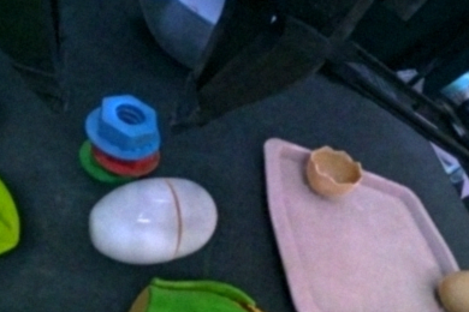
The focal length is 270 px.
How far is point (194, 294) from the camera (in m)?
0.099
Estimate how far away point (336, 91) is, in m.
0.410
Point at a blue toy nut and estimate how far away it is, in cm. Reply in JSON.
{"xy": [113, 139], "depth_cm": 12.2}
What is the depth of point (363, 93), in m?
0.465
